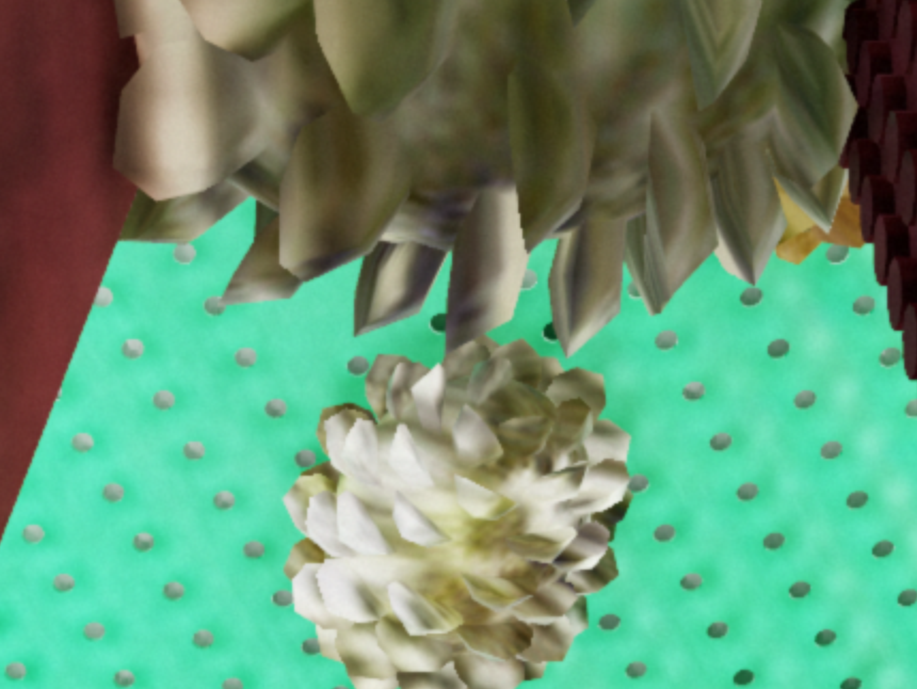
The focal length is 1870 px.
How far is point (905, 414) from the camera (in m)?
0.231
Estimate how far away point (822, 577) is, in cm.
23.6
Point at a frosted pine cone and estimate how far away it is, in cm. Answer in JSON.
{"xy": [433, 562], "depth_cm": 20.6}
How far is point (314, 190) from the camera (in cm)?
8.5
